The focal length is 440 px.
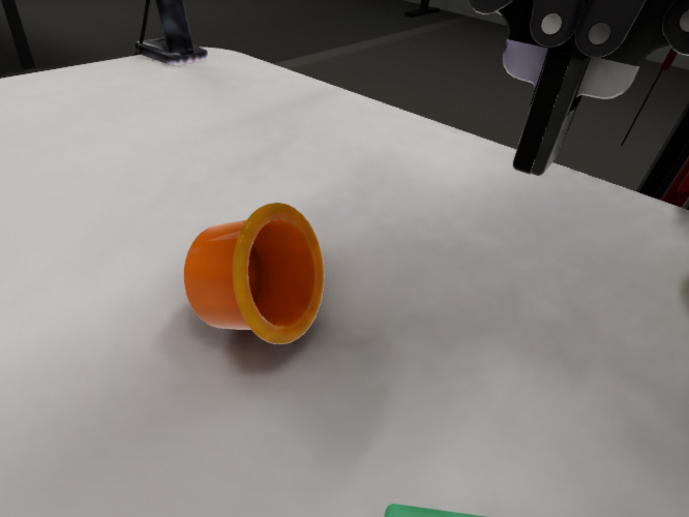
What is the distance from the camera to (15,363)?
0.159 meters

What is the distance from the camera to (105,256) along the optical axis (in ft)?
0.674

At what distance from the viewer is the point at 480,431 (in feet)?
0.519

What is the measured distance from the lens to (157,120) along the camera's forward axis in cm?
32.2

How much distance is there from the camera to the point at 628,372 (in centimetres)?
18.7

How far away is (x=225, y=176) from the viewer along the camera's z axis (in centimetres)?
27.3

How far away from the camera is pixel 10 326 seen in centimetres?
17.0

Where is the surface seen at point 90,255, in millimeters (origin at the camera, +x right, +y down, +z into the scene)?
(-116, -1, 205)

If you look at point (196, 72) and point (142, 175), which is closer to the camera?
point (142, 175)

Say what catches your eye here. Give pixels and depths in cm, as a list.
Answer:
- small orange container [222,264]: 15.0 cm

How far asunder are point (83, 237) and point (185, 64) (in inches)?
10.86

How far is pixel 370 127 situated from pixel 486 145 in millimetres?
96

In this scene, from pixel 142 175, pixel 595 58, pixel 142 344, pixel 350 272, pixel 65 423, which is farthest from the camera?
pixel 142 175

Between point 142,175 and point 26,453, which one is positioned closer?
point 26,453

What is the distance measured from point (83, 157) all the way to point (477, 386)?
256 millimetres

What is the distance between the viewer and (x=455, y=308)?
205 millimetres

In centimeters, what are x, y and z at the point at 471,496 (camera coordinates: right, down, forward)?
(4.0, 7.5, 14.0)

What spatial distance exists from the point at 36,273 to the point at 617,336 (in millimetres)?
259
